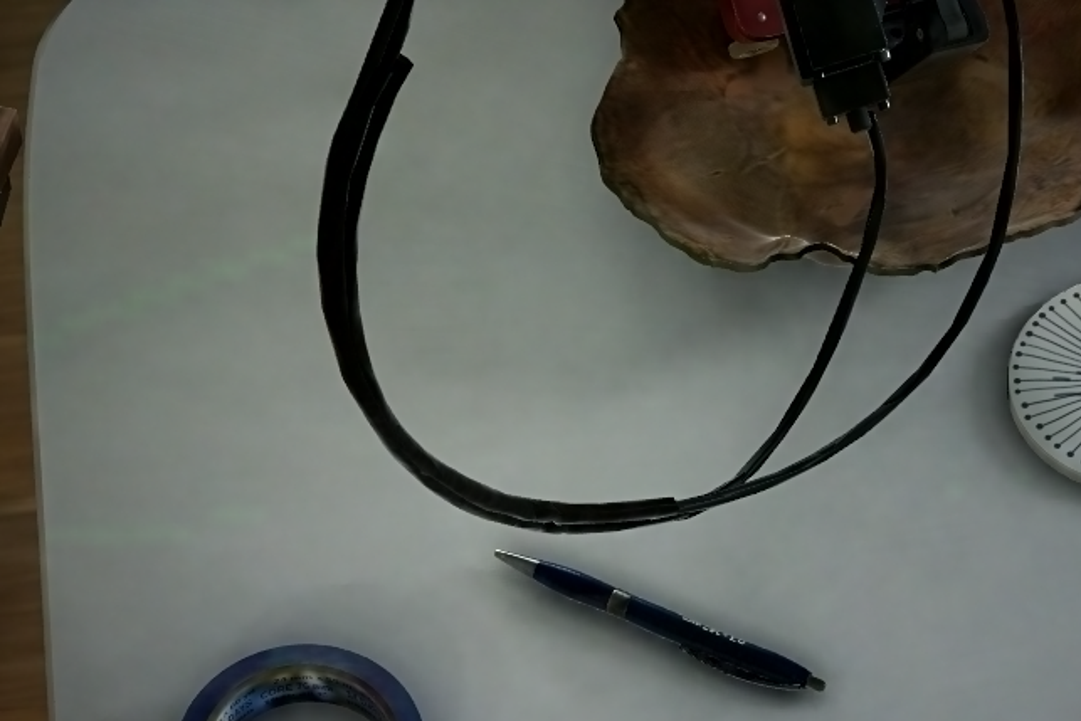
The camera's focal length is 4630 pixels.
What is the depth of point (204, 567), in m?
1.828
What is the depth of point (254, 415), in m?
1.869
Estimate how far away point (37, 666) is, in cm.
266.7
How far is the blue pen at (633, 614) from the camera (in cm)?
185.5
